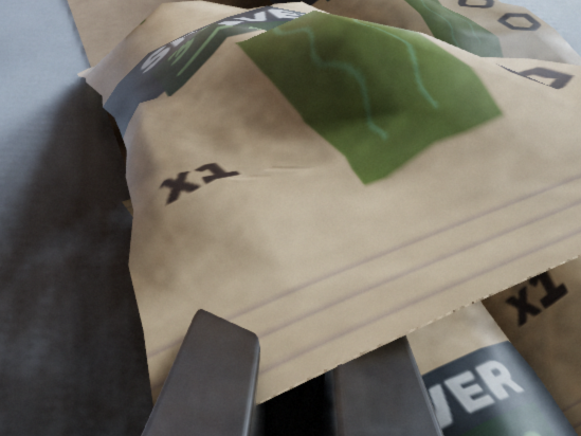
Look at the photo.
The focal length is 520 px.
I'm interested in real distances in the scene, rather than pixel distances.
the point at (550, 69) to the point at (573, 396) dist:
59 millimeters
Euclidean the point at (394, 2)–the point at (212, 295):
112 millimeters
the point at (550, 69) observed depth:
67 millimeters
